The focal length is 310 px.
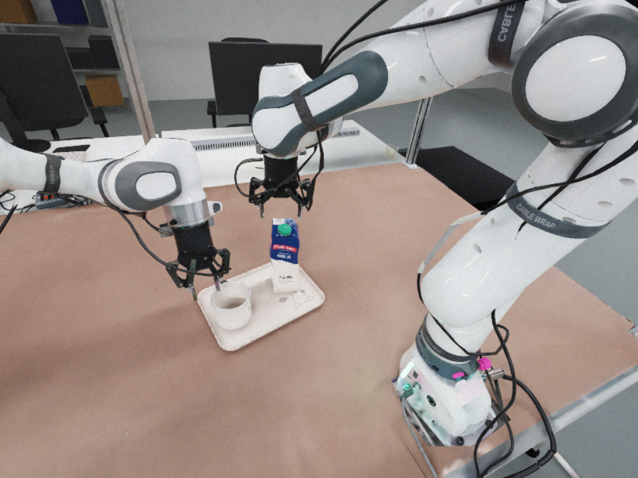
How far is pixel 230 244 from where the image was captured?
1070 mm

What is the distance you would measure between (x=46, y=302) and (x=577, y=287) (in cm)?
157.0

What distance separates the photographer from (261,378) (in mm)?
727

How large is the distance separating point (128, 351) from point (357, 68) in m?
0.78

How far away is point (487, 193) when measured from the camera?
1.60 m

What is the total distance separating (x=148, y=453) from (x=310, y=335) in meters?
0.39

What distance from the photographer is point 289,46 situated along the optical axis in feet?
5.33

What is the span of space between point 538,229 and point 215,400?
0.68 m

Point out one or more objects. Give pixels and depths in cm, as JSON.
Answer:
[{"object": "white cup", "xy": [236, 302], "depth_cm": 87.1}]

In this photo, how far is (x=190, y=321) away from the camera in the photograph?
2.721ft

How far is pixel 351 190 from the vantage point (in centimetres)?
141.1

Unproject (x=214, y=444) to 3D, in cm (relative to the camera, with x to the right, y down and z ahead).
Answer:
(-20.0, 39.4, 62.2)

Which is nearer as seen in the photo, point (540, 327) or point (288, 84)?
point (288, 84)

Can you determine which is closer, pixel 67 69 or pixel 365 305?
pixel 365 305

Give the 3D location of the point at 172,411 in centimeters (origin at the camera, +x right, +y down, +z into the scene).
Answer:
(-29.8, 35.1, 66.4)

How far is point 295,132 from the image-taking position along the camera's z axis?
0.48 metres

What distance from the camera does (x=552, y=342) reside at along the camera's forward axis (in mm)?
848

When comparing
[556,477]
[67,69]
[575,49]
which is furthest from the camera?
[67,69]
